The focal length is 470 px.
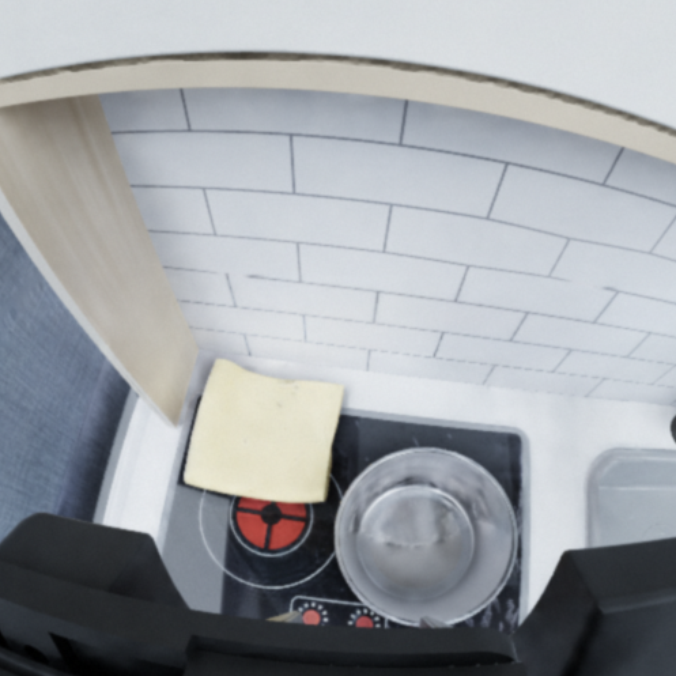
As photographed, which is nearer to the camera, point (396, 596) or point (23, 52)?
point (23, 52)

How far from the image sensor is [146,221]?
263 millimetres

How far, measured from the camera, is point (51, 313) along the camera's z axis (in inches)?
13.80

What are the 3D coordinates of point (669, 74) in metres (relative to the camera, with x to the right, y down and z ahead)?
(0.084, -0.070, 0.087)

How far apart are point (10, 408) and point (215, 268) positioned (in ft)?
0.662

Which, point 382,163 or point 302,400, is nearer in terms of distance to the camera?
point 382,163

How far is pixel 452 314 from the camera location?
0.999ft

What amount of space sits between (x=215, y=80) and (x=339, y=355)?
0.900ft

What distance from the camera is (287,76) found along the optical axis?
0.113 metres

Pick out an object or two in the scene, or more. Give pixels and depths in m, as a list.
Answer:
- silver metal pot (422, 531): 0.318 m
- yellow cloth (272, 433): 0.348 m

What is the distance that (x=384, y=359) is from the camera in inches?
14.55

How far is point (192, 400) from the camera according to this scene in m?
0.369

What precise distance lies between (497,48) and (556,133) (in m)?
0.099

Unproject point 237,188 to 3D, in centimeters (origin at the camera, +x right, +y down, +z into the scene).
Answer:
(-5.3, -7.8, 23.4)

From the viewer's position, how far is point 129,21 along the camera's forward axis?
99 millimetres

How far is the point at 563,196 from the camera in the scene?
20.4cm

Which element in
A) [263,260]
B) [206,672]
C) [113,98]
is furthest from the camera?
[263,260]

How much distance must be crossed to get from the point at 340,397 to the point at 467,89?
0.278 m
